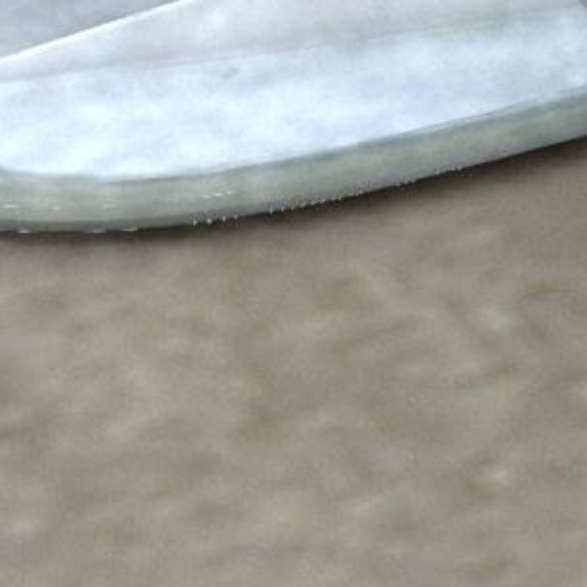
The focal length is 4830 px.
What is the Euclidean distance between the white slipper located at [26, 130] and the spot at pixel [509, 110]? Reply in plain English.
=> From the white slipper located at [26, 130] to the spot at pixel [509, 110] it is 91 mm.
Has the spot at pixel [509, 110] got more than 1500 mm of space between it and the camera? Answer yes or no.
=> No.
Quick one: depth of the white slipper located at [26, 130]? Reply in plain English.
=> From the viewpoint of this photo, the white slipper located at [26, 130] is 903 mm away.
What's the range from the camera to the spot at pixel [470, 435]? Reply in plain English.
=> The distance between the lens and the spot at pixel [470, 435] is 825 mm.
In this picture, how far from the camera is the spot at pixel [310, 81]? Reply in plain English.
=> From where the picture was taken, the spot at pixel [310, 81] is about 900 mm away.
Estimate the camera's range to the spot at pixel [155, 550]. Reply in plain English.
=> The distance from the camera to the spot at pixel [155, 550] is 810 mm.
